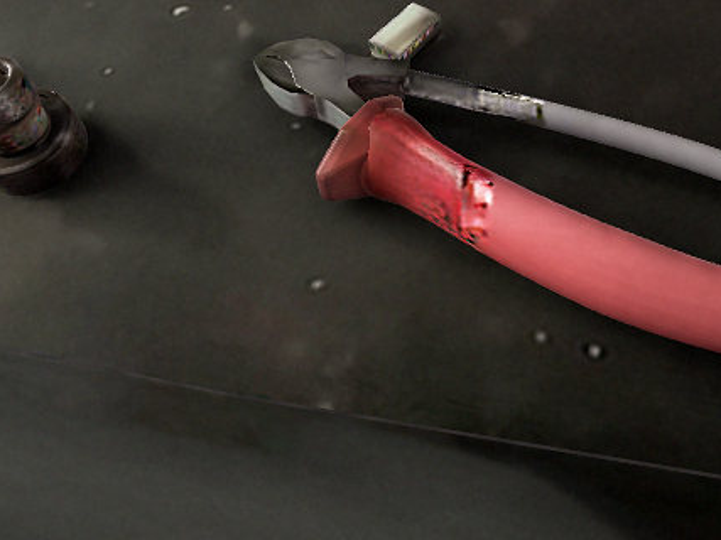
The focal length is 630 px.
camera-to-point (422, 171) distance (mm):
141
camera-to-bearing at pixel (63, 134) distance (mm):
167
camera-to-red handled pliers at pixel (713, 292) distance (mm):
121
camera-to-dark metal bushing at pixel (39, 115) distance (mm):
163
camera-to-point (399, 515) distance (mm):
130
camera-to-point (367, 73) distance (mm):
162
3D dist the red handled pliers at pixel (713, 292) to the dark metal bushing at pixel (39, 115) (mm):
164
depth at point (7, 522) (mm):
139
